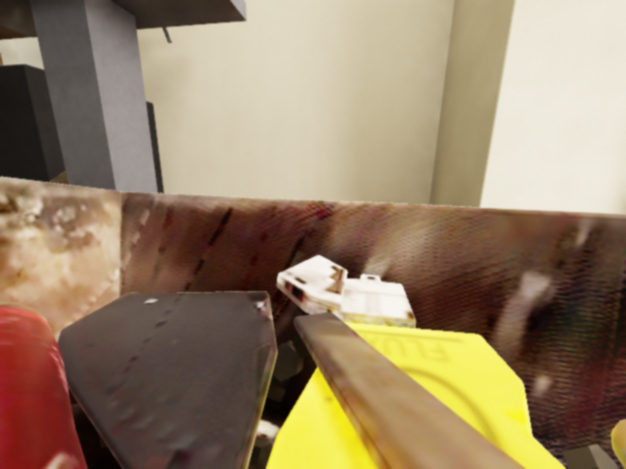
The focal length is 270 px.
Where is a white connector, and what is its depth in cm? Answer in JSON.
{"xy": [362, 299], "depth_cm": 7.5}
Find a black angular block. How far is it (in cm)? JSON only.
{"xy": [207, 378], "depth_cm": 6.2}
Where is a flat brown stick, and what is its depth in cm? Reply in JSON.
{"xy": [410, 437], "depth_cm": 2.5}
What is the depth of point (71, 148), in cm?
19.8
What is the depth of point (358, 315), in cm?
6.7
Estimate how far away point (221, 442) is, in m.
0.048
